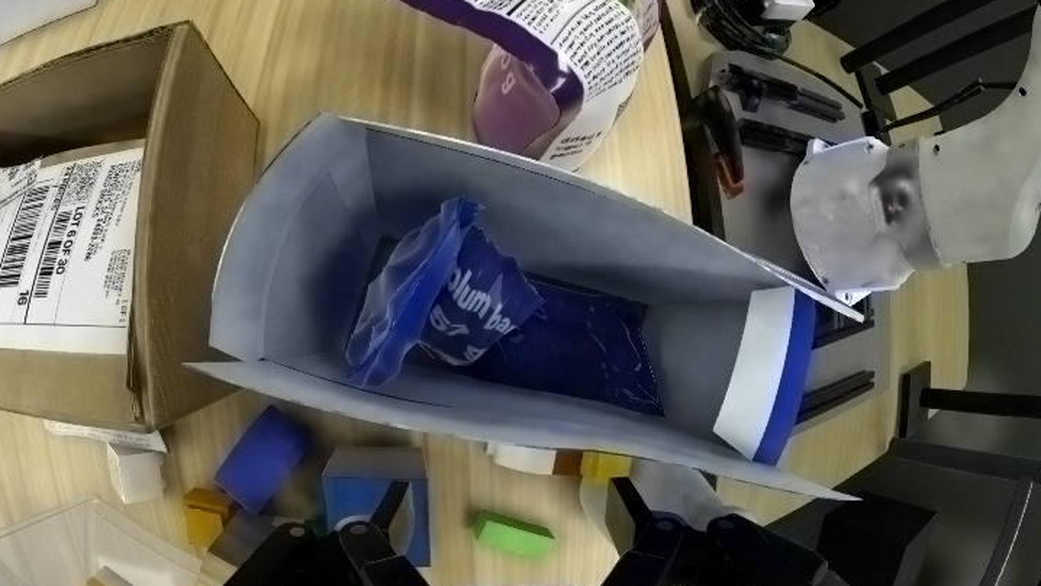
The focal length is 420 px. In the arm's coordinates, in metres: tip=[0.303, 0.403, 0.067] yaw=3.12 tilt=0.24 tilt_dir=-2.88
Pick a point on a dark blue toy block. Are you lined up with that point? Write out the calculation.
Dark blue toy block: at (260, 459)
Spot straight below the gripper: (476, 439)
Gap right in the image ~ -0.122 m
Gap up in the image ~ -0.005 m
Image right, in the arm's axes = (cos(yaw), sin(yaw)) = (cos(3.12), sin(3.12)) = (-1.000, 0.022)
Image up, in the arm's axes = (-sin(yaw), cos(yaw)) = (-0.022, -1.000)
Move = gap right * image right + gap up * image up = -0.122 * (-1.000, 0.022) + (-0.005) * (-0.022, -1.000) = (0.122, 0.002) m
New position = tip + move = (0.303, 0.403) + (0.122, 0.002) = (0.425, 0.405) m
Length of the move = sqrt(0.122**2 + 0.002**2) = 0.122 m
Lined up (within 0.02 m)? 0.122 >= 0.02, so no
